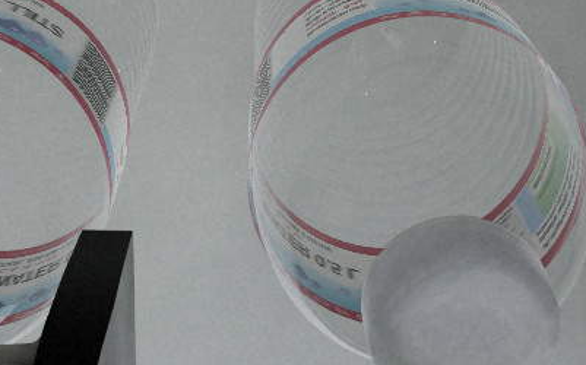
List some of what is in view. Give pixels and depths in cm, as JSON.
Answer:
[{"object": "water bottle", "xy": [351, 13], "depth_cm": 21.8}]

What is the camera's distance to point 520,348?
0.543ft

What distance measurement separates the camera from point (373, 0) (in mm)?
221

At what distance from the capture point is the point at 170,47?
1.144 feet

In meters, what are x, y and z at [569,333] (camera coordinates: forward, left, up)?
(0.391, -0.093, -0.051)

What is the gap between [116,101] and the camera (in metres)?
0.237

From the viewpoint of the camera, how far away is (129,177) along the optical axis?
36.5 centimetres

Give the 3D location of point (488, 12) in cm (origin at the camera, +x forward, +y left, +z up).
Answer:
(22.2, -3.7, 3.3)

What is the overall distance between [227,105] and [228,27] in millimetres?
25

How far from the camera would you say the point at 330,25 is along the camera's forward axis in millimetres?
217

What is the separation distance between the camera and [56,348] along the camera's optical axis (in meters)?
0.122

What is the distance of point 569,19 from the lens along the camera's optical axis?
34.9cm
